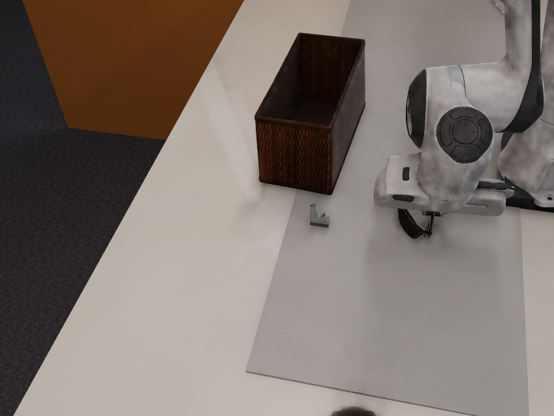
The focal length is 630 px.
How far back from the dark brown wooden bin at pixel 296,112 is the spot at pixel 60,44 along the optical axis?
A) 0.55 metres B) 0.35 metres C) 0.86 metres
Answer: C
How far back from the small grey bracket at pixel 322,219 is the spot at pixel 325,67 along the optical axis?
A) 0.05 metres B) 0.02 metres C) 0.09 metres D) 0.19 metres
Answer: D
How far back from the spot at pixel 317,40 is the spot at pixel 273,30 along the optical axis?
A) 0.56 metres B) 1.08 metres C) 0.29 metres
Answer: C
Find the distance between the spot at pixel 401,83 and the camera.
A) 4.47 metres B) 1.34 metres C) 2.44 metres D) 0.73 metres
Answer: B
